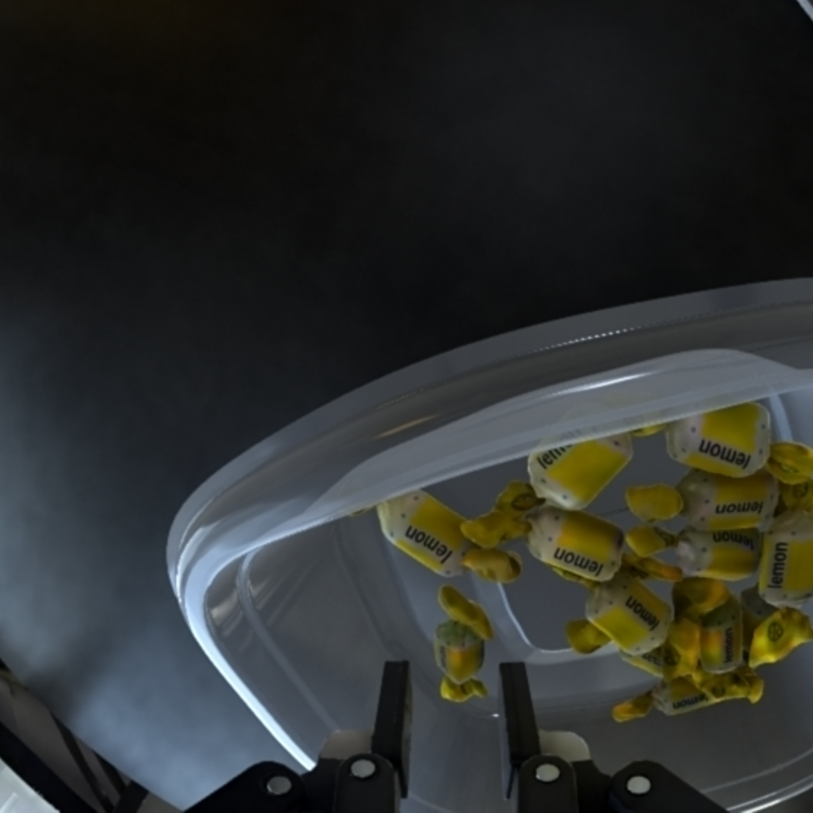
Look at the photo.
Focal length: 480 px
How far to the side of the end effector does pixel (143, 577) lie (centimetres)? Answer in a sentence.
Taken left-right from the claw, pixel (143, 577) is located 13.9 centimetres to the left.

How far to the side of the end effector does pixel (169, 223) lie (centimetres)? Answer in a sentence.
Taken left-right from the claw, pixel (169, 223) is located 8.2 centimetres to the left.

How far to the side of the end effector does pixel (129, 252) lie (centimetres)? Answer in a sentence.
Taken left-right from the claw, pixel (129, 252) is located 10.1 centimetres to the left.

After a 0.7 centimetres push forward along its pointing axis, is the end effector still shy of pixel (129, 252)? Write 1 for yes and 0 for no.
1

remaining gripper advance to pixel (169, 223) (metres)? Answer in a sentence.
Depth-wise, along the approach, pixel (169, 223) lies in front of the fingers by 0.014 metres.

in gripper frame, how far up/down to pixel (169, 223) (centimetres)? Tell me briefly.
The gripper should go 13.2 centimetres up.

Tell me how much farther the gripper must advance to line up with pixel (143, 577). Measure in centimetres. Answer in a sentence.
The forward offset of pixel (143, 577) from the gripper's fingertips along the gripper's pointing direction is 4.9 centimetres.

